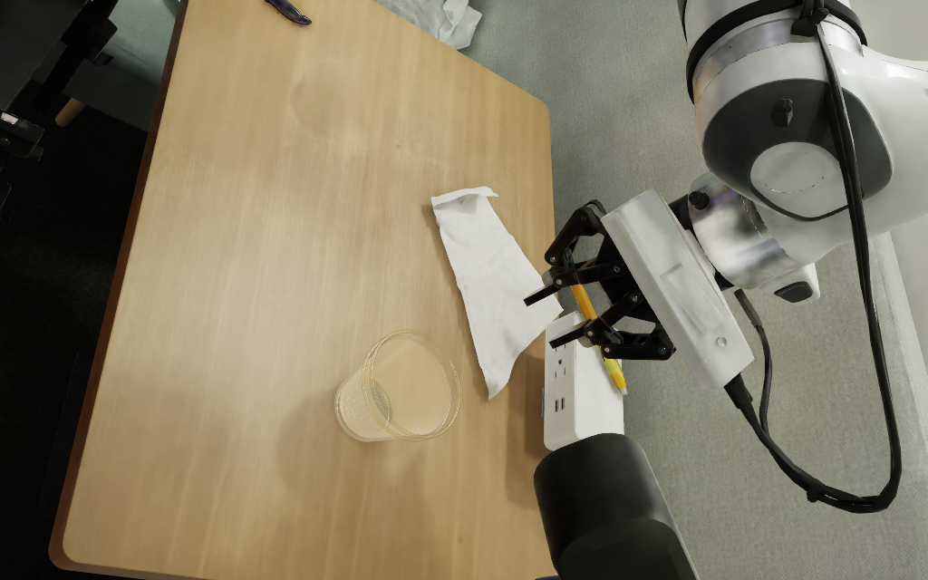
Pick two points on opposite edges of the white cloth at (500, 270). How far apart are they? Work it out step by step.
True size ≈ 18.3 cm
Opposite edges: (476, 187), (524, 349)
Apparent size = √((524 − 476)² + (349 − 187)²) = 169 px
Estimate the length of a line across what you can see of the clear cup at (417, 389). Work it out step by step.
True size ≈ 9.2 cm
Opposite edges: (375, 348), (452, 424)
Apparent size = √((452 − 375)² + (424 − 348)²) = 108 px
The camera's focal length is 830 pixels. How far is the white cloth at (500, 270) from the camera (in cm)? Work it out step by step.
Distance = focal length × true size / apparent size = 830 × 18.3 / 169 = 89.9 cm
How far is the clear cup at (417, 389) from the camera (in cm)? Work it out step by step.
Distance = focal length × true size / apparent size = 830 × 9.2 / 108 = 70.7 cm
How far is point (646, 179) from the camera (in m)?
1.058
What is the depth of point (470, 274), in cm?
87.8
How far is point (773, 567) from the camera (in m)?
0.768
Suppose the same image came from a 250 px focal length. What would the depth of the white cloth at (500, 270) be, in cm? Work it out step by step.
Distance = focal length × true size / apparent size = 250 × 18.3 / 169 = 27.1 cm
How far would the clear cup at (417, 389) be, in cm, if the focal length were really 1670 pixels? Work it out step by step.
Distance = focal length × true size / apparent size = 1670 × 9.2 / 108 = 142.3 cm
